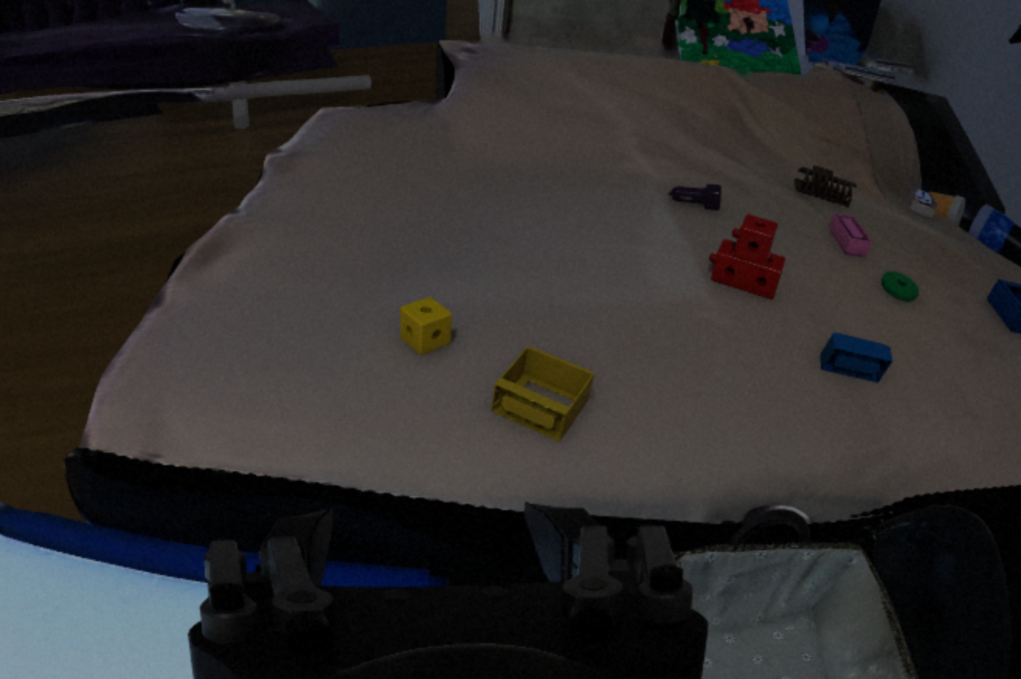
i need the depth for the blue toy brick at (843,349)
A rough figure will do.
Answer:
56 cm
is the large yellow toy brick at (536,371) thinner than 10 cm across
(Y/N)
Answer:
Y
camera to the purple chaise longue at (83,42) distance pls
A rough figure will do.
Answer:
167 cm
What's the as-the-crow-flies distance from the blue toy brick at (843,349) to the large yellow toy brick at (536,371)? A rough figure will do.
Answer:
28 cm
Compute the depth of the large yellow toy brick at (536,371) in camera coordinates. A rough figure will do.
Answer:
60 cm
